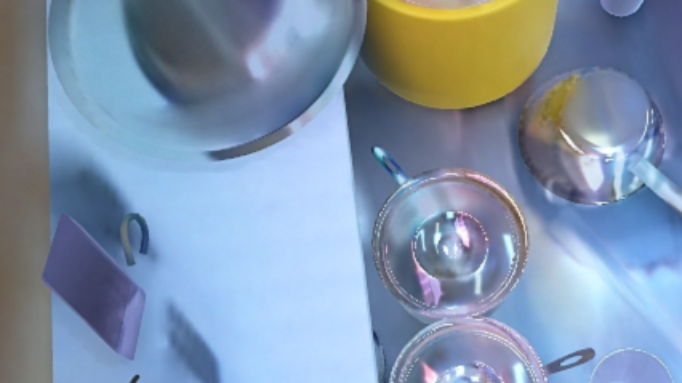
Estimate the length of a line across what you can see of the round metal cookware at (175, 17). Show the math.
Physical span ≈ 32.5 cm
Edges: (48, 17), (366, 17)
Apparent span = 366 - 48 = 318 px
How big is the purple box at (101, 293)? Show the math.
Physical span ≈ 11.5 cm
Edges: (51, 243), (139, 331)
Apparent span = sqrt((139 - 51)^2 + (331 - 243)^2) = 124 px
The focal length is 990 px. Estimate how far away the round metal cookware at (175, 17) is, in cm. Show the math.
Distance from the camera = focal length * physical span / apparent span = 990 * 32.5 / 318 = 101.2 cm
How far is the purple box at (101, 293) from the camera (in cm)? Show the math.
Distance from the camera = focal length * physical span / apparent span = 990 * 11.5 / 124 = 91.8 cm
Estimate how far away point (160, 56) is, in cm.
102.0
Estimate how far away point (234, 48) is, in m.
1.02
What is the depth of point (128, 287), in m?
0.91
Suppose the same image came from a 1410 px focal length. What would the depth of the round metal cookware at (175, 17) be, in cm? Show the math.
Distance from the camera = focal length * physical span / apparent span = 1410 * 32.5 / 318 = 144.1 cm
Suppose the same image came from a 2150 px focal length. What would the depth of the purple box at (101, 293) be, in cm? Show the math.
Distance from the camera = focal length * physical span / apparent span = 2150 * 11.5 / 124 = 199.4 cm
